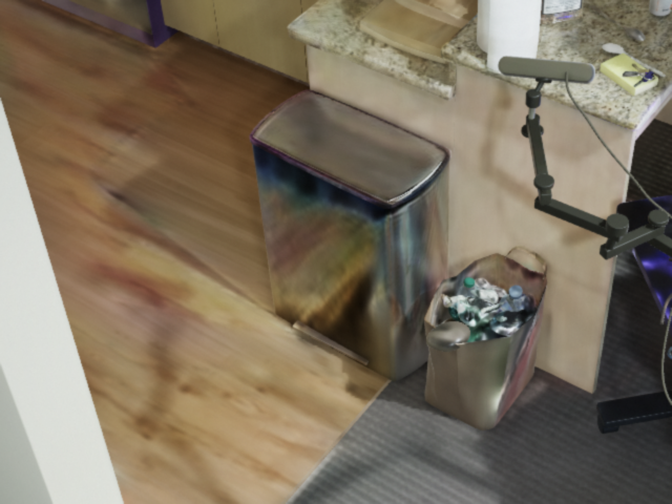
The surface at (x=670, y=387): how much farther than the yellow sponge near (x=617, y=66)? Estimated 0.61m.
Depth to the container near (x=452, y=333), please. About 3.02m from the camera.
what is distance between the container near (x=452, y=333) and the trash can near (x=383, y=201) They're about 0.36m apart.
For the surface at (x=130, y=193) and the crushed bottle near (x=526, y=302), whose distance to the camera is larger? I think the surface at (x=130, y=193).
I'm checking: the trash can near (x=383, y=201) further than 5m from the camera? No.
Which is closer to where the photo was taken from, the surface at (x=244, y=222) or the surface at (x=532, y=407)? The nearer one is the surface at (x=532, y=407).
